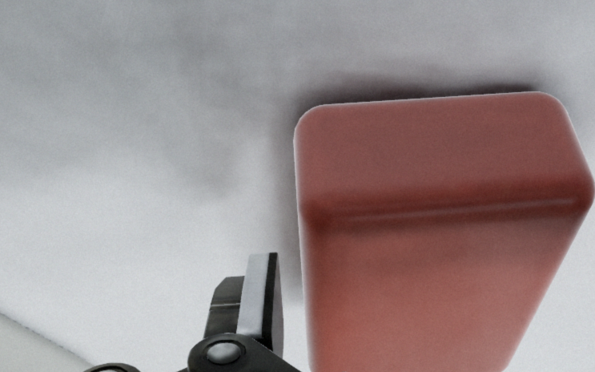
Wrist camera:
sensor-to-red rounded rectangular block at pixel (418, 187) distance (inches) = 5
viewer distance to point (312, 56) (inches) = 6
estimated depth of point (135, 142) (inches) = 7
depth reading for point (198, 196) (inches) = 7
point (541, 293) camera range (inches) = 7
